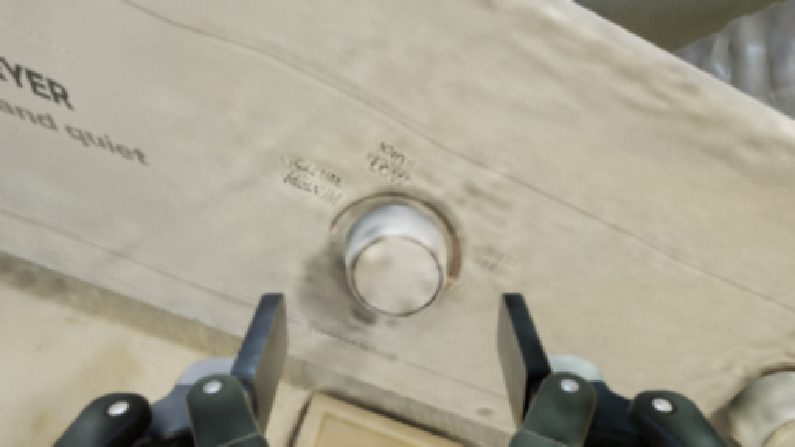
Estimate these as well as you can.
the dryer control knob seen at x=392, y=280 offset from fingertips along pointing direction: 1.7cm.
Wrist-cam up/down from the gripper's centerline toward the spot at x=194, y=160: Up.
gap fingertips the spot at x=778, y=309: 15.7cm.
